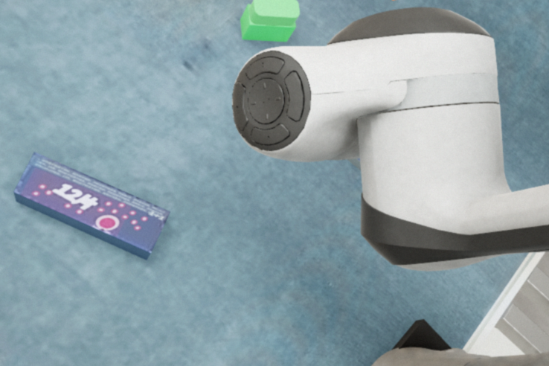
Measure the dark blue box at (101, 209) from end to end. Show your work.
Physical size ≈ 16.1 cm
Edge pixels: (22, 174), (159, 236)
Size in pixels = √((159 − 22)² + (236 − 174)²) = 150 px
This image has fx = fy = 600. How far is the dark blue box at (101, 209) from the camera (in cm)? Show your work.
Depth = focal length × physical size / size in pixels = 600 × 16.1 / 150 = 64.4 cm
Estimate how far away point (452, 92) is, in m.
0.386
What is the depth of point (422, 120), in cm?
39.0
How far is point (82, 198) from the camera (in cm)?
65.4
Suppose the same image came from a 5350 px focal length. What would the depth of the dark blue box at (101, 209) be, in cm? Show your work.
Depth = focal length × physical size / size in pixels = 5350 × 16.1 / 150 = 574.2 cm
